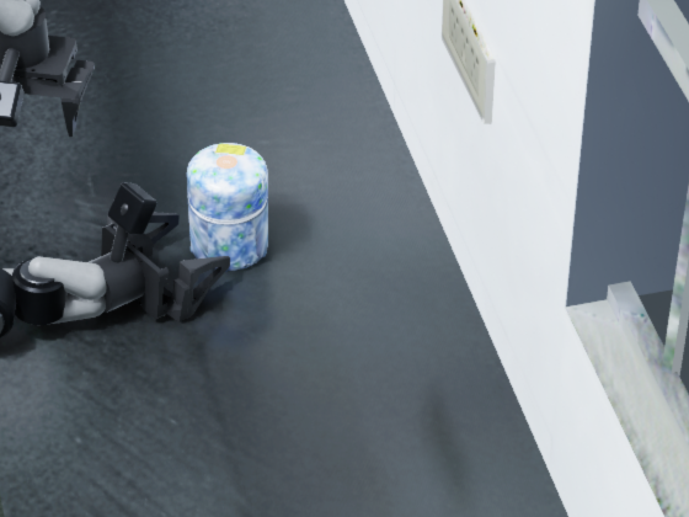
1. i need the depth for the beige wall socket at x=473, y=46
Depth: 7.7 ft.
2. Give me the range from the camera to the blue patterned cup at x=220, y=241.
Roughly 8.4 ft.
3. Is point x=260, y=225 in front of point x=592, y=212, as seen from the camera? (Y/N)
N
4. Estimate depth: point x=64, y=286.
Around 8.1 ft.
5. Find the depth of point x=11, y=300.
Point x=11, y=300 sits about 8.0 ft away.
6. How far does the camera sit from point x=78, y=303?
Depth: 8.1 ft.
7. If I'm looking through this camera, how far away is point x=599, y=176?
6.9 ft from the camera.
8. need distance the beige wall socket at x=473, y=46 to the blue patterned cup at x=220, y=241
Close to 1.3 ft.
